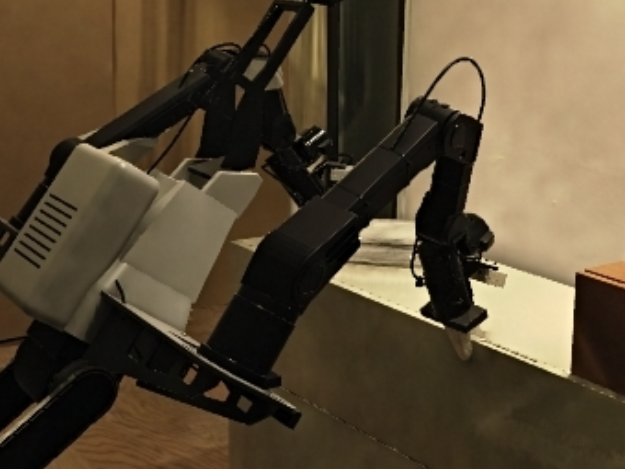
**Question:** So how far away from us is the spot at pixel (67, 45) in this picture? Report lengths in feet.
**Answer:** around 11.0 ft

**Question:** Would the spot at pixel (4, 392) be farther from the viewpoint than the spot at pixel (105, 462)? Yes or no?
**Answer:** no

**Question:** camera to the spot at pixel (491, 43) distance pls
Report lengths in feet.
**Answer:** around 7.1 ft

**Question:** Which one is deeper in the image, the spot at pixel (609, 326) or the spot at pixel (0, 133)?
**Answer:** the spot at pixel (0, 133)

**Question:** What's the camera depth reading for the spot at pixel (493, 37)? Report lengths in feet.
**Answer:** around 7.1 ft

